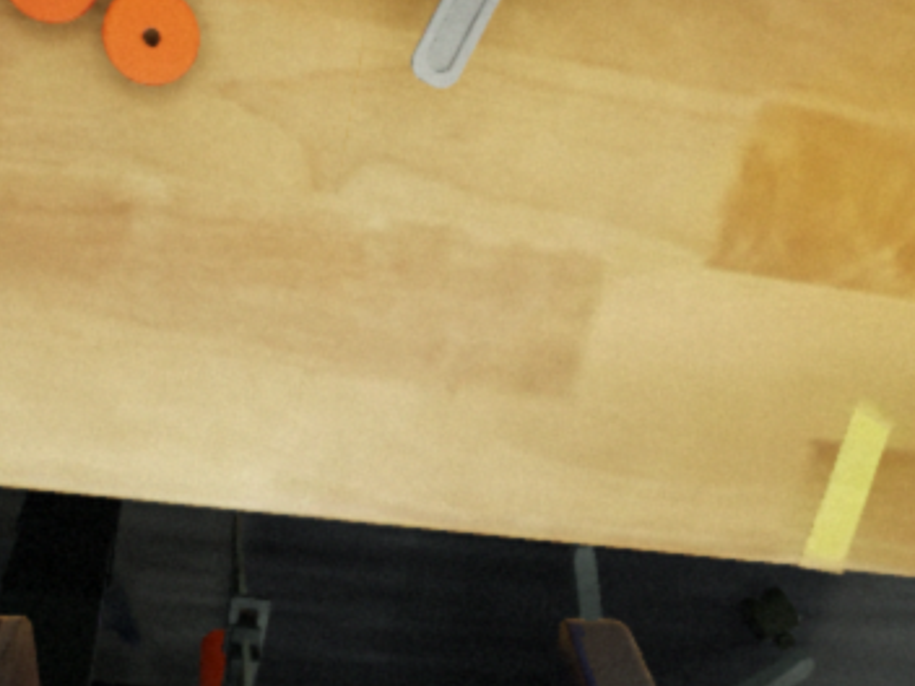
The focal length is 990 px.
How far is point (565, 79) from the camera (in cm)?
42.3
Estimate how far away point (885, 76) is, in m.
0.443
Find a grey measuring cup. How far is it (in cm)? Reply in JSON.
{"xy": [443, 35], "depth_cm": 35.8}
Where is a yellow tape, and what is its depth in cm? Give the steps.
Position in the image: (830, 557)
Edge pixels: (820, 568), (873, 421)
Span in pixels = √((873 − 820)² + (568 − 421)²) = 156 px
Physical span ≈ 8.4 cm
Depth = focal length × physical span / span in pixels = 990 × 8.4 / 156 = 53.3 cm
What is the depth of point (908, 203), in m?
0.465
